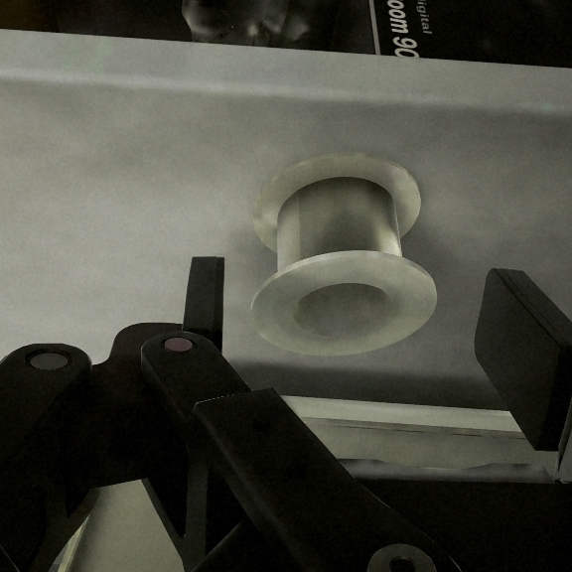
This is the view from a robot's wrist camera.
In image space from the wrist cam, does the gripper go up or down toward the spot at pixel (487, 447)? down
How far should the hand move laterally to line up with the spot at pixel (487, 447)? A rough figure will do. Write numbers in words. right five centimetres
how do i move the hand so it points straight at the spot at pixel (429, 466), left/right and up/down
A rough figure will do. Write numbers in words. right three centimetres, then down six centimetres
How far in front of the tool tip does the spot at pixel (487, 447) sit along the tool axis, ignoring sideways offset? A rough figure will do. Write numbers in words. three centimetres
